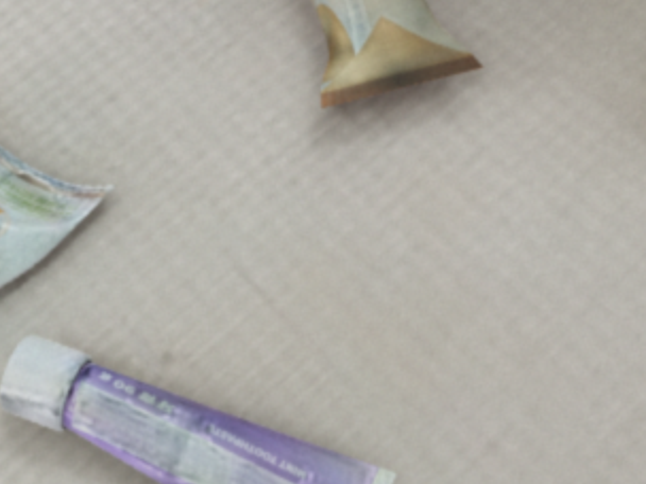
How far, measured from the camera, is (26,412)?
475 millimetres

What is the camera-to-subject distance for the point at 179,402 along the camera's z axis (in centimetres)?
48.1

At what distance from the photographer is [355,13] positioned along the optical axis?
0.569 metres

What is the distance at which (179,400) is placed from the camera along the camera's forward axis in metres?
0.482

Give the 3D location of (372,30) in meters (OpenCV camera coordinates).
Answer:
(0.022, -0.097, 0.566)

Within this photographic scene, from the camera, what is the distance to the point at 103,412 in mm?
470

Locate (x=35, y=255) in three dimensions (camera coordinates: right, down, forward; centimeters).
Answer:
(-12.8, 0.6, 52.5)

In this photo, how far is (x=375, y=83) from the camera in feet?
1.837

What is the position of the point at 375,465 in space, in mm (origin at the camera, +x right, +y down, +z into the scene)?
(22, 92, 489)

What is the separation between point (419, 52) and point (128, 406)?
0.217m

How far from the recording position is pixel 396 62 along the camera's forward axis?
0.565m

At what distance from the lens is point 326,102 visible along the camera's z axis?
55.5 cm

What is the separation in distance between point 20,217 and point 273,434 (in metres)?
0.152

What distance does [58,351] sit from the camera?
0.479 meters
